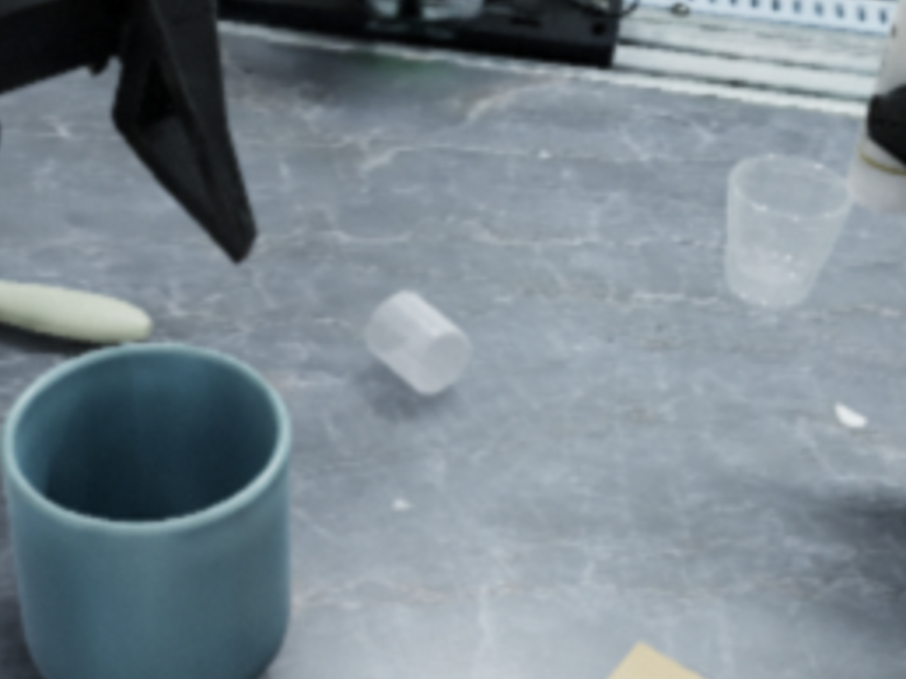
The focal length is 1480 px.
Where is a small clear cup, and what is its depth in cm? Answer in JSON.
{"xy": [781, 250], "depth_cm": 53.8}
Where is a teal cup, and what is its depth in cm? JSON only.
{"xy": [141, 551], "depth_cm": 35.2}
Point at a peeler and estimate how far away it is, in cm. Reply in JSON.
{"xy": [110, 316], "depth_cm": 52.0}
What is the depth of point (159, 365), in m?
0.41
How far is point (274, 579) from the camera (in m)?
0.39
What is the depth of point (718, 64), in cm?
72.0
